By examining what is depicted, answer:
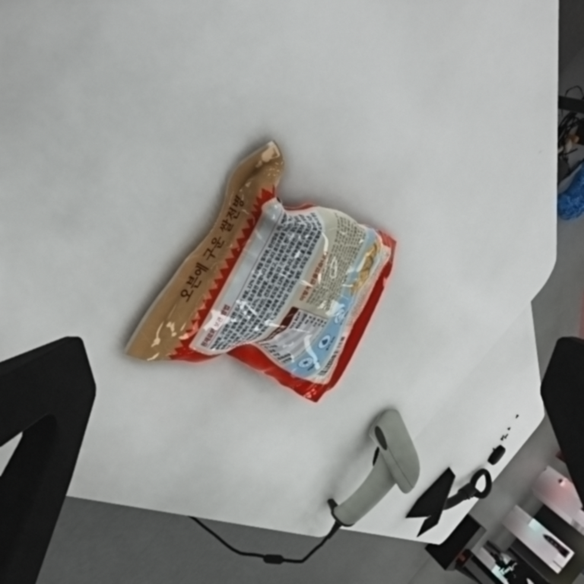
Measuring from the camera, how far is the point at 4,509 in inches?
2.70

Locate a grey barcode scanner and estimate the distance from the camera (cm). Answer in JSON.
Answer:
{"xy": [393, 437], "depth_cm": 59.4}

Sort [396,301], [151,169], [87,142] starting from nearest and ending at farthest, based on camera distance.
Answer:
[87,142]
[151,169]
[396,301]

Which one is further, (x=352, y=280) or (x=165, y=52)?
(x=352, y=280)

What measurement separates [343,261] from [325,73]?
129 millimetres

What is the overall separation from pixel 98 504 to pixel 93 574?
14.59 inches

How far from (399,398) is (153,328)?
16.95 inches

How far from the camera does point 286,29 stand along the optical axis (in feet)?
0.876

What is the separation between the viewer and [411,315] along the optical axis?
0.537 meters

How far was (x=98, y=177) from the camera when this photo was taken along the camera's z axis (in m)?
0.242

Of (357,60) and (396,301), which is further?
(396,301)

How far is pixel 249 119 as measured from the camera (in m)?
0.281

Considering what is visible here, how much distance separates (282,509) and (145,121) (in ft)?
1.655

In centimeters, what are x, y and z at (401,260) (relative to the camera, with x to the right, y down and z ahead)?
(11.4, -3.3, 46.6)

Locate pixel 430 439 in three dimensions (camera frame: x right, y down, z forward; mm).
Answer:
(296, 314, 960)

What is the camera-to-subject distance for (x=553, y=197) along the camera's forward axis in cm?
62.4

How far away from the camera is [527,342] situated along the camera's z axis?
1.054 metres

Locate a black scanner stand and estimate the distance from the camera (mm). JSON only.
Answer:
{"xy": [438, 488], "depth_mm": 1128}

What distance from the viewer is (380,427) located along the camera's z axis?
60.4 centimetres

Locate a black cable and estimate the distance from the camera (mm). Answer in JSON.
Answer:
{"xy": [279, 558], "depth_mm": 683}
